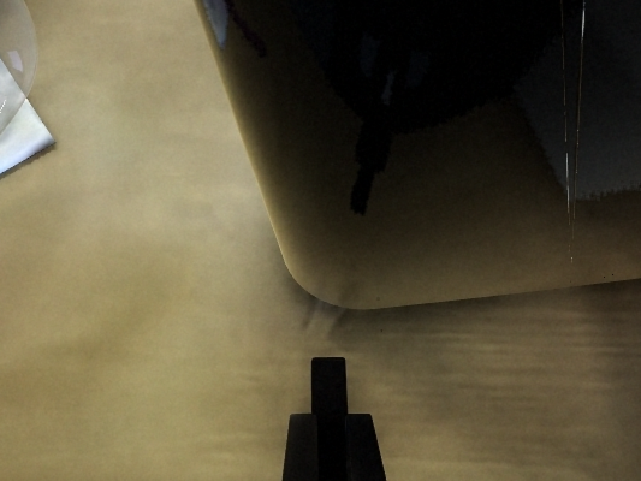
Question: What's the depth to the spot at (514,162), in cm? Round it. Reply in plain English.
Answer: Along the camera's viewing axis, the spot at (514,162) is 6 cm out.

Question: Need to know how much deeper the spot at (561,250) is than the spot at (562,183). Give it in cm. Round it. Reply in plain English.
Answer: Relative to the camera, the spot at (561,250) is deeper than the spot at (562,183) by 4 cm.

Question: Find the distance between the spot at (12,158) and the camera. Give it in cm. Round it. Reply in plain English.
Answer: The camera sees the spot at (12,158) at a depth of 20 cm.

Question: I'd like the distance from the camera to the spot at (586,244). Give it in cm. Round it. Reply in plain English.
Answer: The spot at (586,244) sits 10 cm from the camera.

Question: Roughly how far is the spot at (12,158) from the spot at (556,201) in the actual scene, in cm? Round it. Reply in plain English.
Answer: The estimated distance from the spot at (556,201) to the spot at (12,158) is 26 cm.

